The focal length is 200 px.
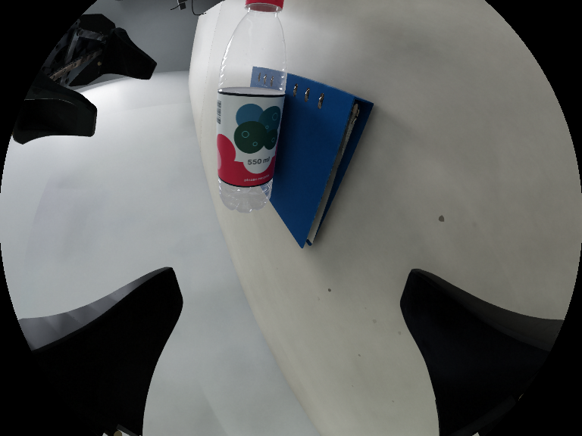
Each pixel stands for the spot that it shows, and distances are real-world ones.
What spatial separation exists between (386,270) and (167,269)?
139 millimetres

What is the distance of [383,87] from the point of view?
0.104m

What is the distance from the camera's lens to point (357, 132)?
0.132 meters

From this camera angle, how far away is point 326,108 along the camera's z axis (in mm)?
128

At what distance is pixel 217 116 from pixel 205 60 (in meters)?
0.807

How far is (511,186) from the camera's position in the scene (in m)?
0.054

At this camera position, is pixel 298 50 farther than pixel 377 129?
Yes

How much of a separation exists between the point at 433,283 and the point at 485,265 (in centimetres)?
5.6

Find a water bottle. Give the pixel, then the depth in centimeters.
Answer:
(253, 72), 12.2 centimeters

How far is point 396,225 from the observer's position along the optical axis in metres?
0.122

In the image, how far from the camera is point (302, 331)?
0.274 metres

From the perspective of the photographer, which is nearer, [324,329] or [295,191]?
[295,191]

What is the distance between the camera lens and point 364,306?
0.522 ft

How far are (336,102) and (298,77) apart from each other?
0.178 feet

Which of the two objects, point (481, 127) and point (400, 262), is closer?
point (481, 127)

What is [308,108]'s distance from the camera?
14.5cm

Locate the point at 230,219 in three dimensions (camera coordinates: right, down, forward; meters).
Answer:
(-0.159, 0.005, 0.513)

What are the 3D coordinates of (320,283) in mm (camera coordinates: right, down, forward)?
(32, 72, 213)
